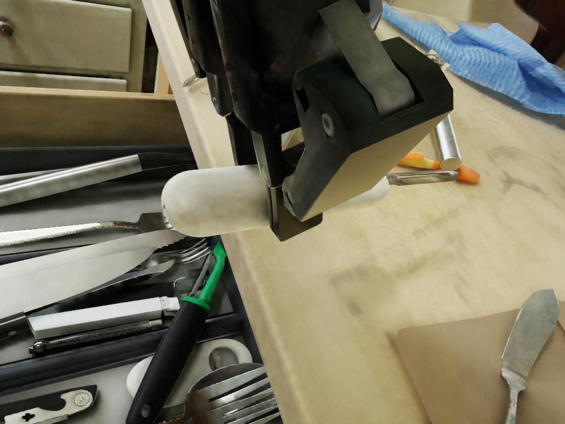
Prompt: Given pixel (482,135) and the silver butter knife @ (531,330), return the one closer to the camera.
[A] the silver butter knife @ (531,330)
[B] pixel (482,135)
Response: [A]

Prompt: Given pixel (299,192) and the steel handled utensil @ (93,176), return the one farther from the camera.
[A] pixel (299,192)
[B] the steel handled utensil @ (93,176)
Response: [B]

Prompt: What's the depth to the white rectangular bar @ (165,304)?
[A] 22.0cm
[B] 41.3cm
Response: [B]

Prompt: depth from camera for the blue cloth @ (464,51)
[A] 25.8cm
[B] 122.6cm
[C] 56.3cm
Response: [C]

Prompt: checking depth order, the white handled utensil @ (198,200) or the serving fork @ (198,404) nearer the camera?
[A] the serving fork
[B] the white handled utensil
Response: [B]

